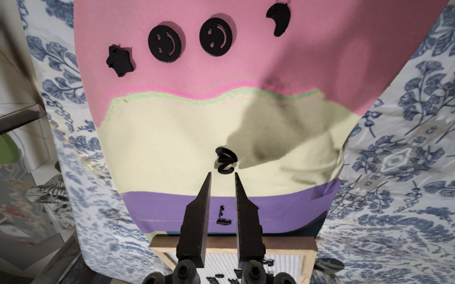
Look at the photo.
<question>I want to know how far the black character at (230,160) is from the camera.
Options: 9.2 inches | 34.5 inches | 17.9 inches | 4.8 inches</question>
<answer>4.8 inches</answer>
<question>What width must the gripper clear to close on the black smiley at (152,43)?
Options: 0.7 inches | 1.6 inches | 7.4 inches | 3.4 inches</question>
<answer>0.7 inches</answer>
<question>What's the 3D distance the black character at (230,160) to the black smiley at (152,43)?
Options: 16.8 inches | 5.9 inches | 3.5 inches | 10.0 inches</question>
<answer>3.5 inches</answer>
